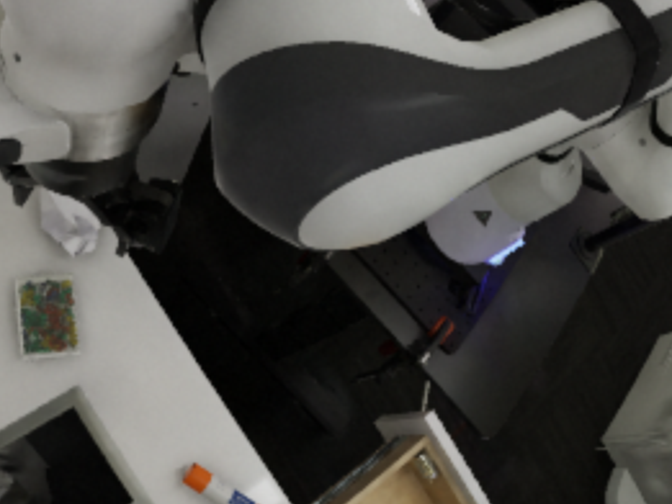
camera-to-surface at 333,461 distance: 158 centimetres
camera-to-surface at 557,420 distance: 196 centimetres
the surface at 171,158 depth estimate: 116 centimetres
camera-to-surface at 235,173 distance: 20 centimetres
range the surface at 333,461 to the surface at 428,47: 154 centimetres
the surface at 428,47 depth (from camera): 19 centimetres
